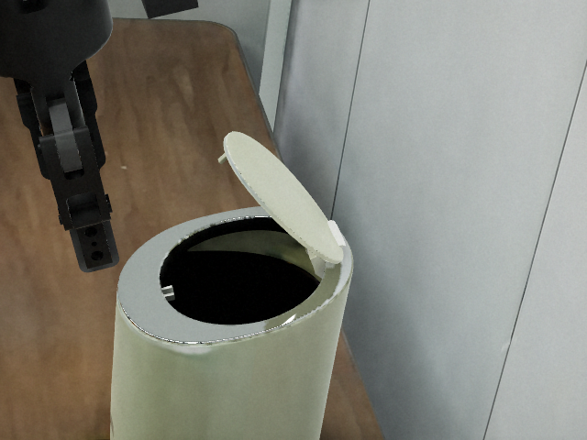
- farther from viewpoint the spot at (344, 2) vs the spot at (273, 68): spot at (273, 68)
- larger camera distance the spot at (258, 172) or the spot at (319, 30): spot at (319, 30)
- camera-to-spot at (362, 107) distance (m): 1.26
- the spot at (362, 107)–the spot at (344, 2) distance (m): 0.11
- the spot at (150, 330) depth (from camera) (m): 0.78
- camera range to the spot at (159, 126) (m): 1.25
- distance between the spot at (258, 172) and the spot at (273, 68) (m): 0.80
